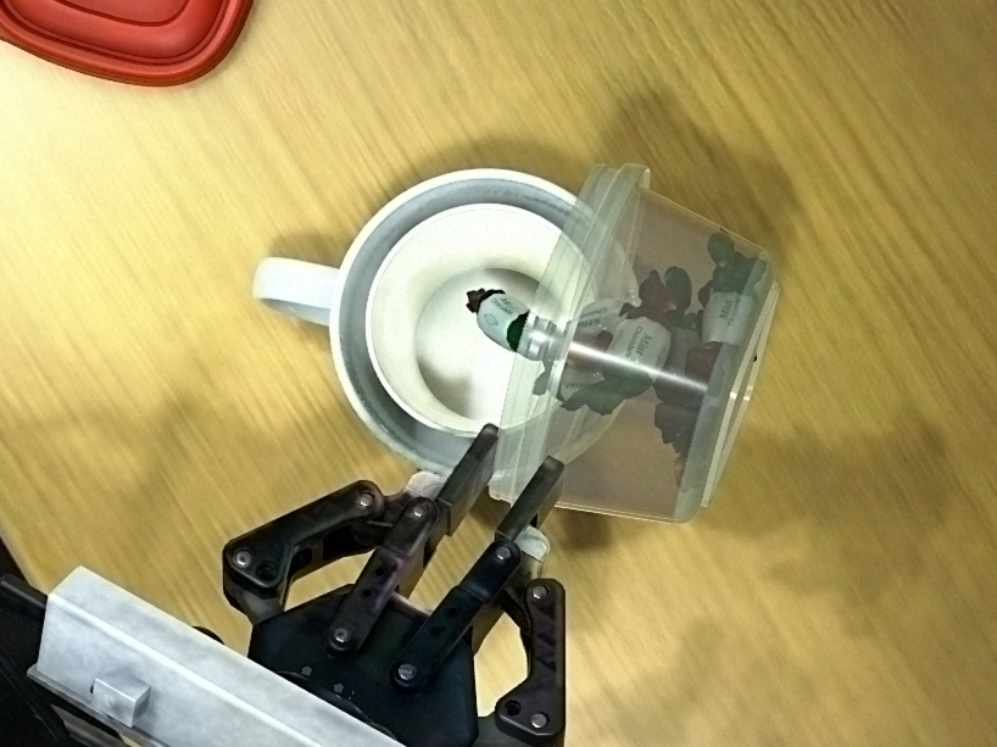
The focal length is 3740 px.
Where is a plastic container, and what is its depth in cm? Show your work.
Location: (624, 286)
Edge pixels: (587, 511), (688, 209)
Size in pixels = sqrt((688 - 587)^2 + (511 - 209)^2) = 318 px
Actual size ≈ 11.1 cm
Distance = focal length * actual size / size in pixels = 3740 * 11.1 / 318 = 130.5 cm
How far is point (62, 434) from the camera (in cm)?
152.0
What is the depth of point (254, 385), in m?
1.516
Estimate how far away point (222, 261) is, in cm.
152.0
